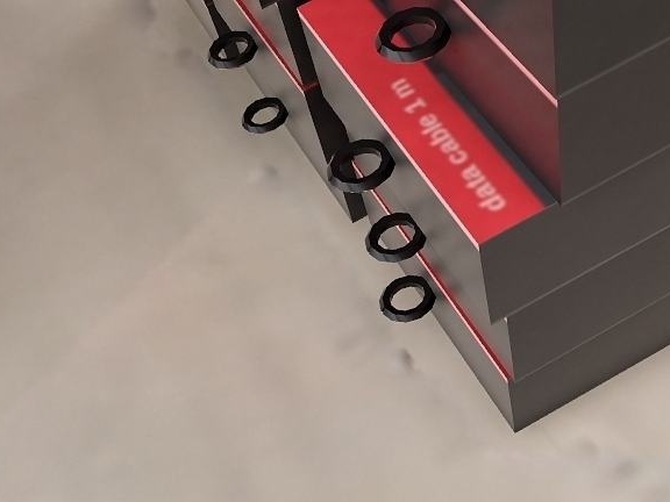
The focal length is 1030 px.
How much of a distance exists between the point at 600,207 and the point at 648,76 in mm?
31

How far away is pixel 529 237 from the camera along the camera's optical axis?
18.4 centimetres

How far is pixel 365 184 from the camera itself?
0.205m

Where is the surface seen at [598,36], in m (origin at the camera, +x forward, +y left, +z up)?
(0.151, -0.039, 0.031)

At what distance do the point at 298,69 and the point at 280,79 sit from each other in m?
0.027

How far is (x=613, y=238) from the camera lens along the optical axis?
7.80 inches

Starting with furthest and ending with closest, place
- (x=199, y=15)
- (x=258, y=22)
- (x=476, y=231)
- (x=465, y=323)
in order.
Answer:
1. (x=199, y=15)
2. (x=258, y=22)
3. (x=465, y=323)
4. (x=476, y=231)

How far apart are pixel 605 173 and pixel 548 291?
1.23 inches

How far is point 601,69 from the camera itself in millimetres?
157

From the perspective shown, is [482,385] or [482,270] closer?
[482,270]

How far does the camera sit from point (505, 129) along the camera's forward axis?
186mm

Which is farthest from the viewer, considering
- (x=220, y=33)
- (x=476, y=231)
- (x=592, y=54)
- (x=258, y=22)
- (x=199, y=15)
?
(x=199, y=15)

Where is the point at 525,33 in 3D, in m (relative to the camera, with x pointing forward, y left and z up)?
(0.155, -0.029, 0.033)

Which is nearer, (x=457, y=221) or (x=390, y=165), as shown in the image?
(x=457, y=221)

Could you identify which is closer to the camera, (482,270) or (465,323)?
(482,270)

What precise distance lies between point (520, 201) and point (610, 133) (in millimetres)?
20

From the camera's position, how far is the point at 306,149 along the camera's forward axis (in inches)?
11.89

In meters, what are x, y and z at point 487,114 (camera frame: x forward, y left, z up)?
(0.191, -0.028, 0.025)

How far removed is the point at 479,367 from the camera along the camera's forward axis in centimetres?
24.6

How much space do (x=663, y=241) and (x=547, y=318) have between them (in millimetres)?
28

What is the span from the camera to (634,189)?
0.189 m

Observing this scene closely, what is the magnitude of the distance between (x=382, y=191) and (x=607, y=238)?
0.070m

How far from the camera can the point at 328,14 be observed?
0.721ft
